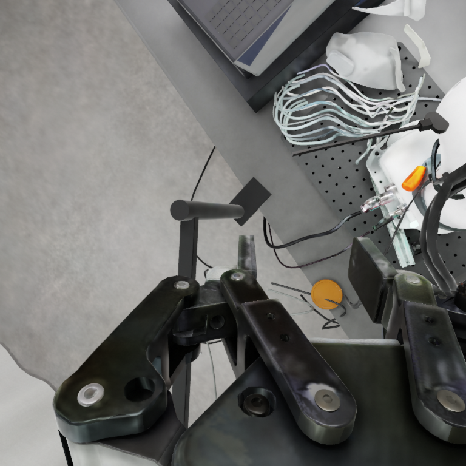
[request] How far above or below the gripper's pointing line is point <438, 116> in the wrist camera image?
[reply] up by 0.062 meters
[request] Say whether the arm needs to shift left or right to align with point <455, 143>.
[reply] right
[request] How far is it from the fingertips to point <455, 88>?
[reply] 0.321 meters
[request] Need the left-right offset of point <438, 116> wrt the fingertips.
[reply] right by 0.061 meters
[request] what's the forward distance to point <455, 143> from the fingertips along the approach axis
[reply] 0.223 meters
